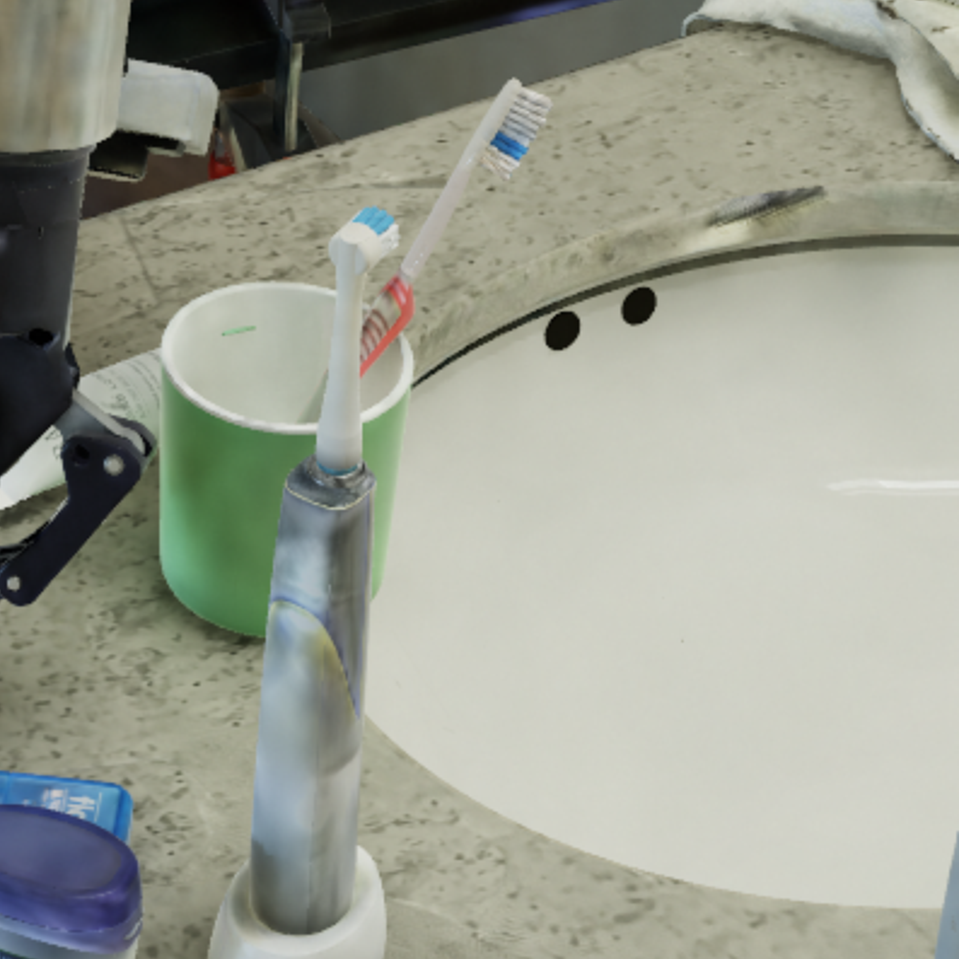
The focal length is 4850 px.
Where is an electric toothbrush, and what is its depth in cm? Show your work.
Position in the image: (312, 774)
Edges: (261, 692), (364, 697)
Size in the image = sqrt((364 - 261)**2 + (697 - 692)**2) = 103 px
Real size ~ 2.8 cm
Depth = focal length * real size / size in the image = 4850 * 2.8 / 103 = 131.8 cm
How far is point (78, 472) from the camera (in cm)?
138.7
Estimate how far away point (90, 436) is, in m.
1.39
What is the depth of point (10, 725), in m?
1.46
